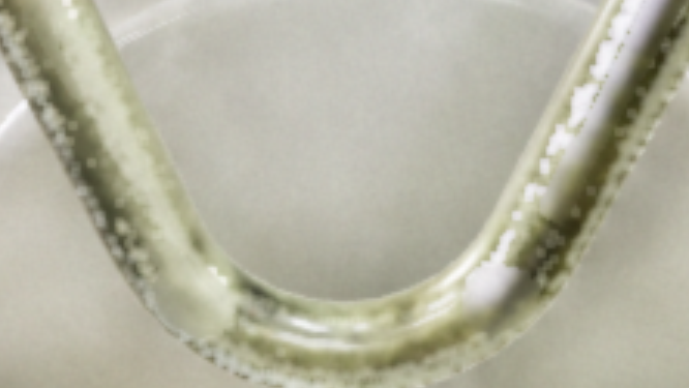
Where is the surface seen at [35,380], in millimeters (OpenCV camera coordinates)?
(-29, 18, 122)

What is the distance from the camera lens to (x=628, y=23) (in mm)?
82

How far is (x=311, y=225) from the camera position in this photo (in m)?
0.12

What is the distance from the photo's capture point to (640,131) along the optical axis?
0.280 ft

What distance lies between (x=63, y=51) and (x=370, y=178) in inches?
1.51

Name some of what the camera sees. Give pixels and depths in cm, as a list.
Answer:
- grate (187,302): 9.0 cm

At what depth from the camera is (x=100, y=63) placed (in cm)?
8.3

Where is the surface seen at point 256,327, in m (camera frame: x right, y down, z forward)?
(-0.006, 0.009, 0.092)

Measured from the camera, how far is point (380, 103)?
11.1cm

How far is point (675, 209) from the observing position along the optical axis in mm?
116

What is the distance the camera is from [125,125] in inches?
3.34

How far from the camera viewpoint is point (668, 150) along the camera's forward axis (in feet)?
0.37
